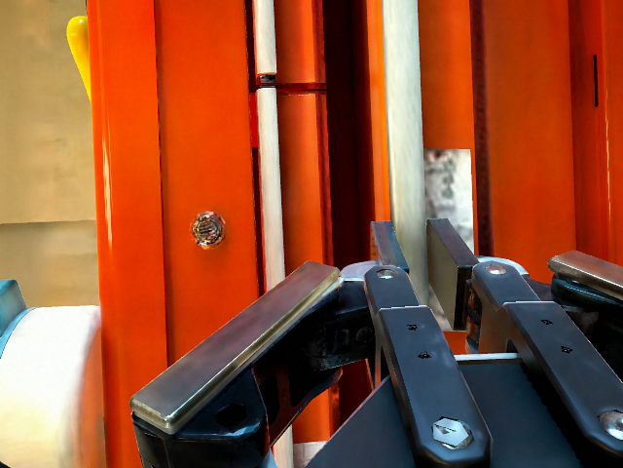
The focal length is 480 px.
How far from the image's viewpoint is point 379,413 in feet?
0.28

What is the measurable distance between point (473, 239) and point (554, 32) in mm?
227

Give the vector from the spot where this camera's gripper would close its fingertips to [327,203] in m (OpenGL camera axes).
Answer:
(-0.024, 0.024, -0.141)

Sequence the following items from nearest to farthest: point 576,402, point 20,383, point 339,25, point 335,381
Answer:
point 576,402 → point 335,381 → point 20,383 → point 339,25

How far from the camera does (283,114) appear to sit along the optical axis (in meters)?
0.31

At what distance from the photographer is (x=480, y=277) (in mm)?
122

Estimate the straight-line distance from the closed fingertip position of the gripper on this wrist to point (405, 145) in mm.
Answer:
35

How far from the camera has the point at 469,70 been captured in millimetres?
187

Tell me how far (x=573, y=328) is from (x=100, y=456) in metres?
0.28

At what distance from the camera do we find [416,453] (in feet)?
0.24

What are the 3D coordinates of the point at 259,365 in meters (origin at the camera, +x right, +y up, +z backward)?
(-0.011, -0.027, -0.098)

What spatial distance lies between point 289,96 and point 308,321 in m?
0.23

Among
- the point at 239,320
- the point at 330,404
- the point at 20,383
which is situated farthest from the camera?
the point at 330,404

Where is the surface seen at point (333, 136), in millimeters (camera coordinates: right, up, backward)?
(17, 78, -386)

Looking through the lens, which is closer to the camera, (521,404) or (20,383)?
(521,404)

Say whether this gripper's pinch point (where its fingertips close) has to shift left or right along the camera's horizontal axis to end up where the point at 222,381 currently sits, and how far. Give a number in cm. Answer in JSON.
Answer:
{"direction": "left", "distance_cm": 5.0}

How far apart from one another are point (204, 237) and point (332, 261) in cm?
8.5

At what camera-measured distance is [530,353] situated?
9.0 cm

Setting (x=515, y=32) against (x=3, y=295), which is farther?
(x=515, y=32)

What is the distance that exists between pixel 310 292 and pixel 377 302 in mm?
16

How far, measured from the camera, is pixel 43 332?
264mm

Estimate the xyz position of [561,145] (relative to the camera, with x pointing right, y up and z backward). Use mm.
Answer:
(173, 61, -334)

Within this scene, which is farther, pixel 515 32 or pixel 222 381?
pixel 515 32

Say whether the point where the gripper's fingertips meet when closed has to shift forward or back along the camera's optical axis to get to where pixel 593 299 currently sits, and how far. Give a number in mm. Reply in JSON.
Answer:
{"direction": "back", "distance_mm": 59}

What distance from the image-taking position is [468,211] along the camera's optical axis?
7.40 inches

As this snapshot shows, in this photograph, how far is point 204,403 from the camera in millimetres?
85
